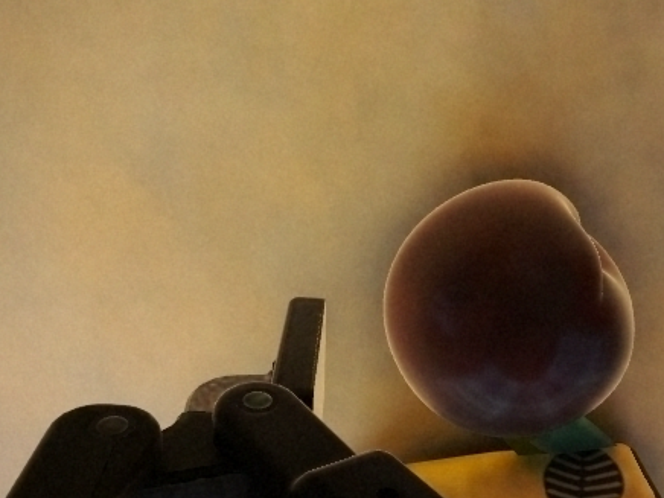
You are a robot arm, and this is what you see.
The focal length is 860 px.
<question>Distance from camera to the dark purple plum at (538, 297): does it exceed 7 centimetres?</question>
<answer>yes</answer>
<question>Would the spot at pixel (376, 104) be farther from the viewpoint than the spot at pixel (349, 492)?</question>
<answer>yes</answer>
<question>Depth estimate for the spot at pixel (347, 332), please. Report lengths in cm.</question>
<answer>approx. 21.8 centimetres</answer>
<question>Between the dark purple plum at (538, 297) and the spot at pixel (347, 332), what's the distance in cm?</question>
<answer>approx. 7.1 centimetres</answer>
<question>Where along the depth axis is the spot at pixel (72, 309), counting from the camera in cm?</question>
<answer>approx. 21.9 centimetres</answer>
